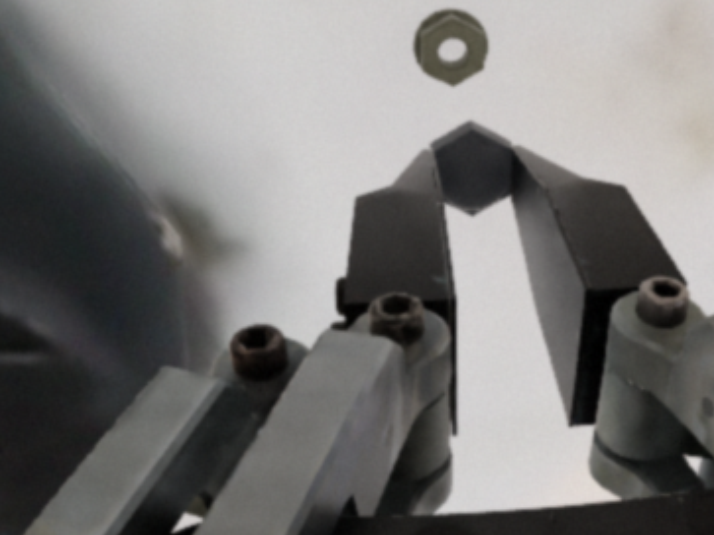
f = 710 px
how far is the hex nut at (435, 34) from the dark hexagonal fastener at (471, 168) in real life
~45 millimetres.
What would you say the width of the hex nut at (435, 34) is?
~14 millimetres.
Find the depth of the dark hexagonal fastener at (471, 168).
~123 millimetres.
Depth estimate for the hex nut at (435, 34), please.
~154 millimetres.
